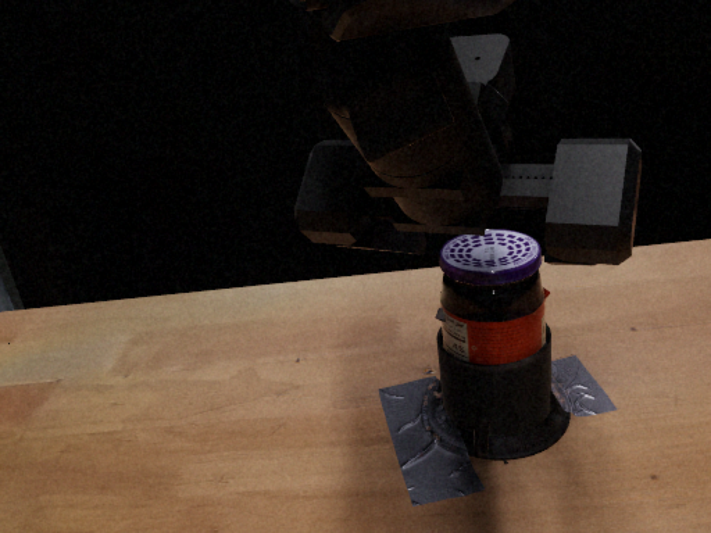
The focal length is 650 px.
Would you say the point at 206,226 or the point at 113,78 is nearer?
the point at 113,78

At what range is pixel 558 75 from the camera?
861 millimetres

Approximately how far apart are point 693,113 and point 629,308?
0.41m

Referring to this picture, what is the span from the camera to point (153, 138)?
3.023 feet

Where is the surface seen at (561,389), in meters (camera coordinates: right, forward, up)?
(0.157, 0.494, -0.094)

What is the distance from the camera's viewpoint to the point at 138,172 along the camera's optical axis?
3.113ft

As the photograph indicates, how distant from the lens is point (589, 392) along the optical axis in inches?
19.45

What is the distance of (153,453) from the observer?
49.8cm

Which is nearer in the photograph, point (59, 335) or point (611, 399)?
point (611, 399)

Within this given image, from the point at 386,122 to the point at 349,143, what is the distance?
0.15 meters

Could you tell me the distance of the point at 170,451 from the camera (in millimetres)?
496

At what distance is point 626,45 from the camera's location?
83.2 centimetres

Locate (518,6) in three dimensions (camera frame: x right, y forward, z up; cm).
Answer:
(20.9, 83.2, 33.4)

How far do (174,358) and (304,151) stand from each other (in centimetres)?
38.2

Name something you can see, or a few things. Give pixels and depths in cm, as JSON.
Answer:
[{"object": "jar", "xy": [502, 335], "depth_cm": 41.9}]

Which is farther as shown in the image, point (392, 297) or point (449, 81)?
point (392, 297)

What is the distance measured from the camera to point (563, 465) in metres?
0.43

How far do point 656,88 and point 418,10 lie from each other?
2.512 feet
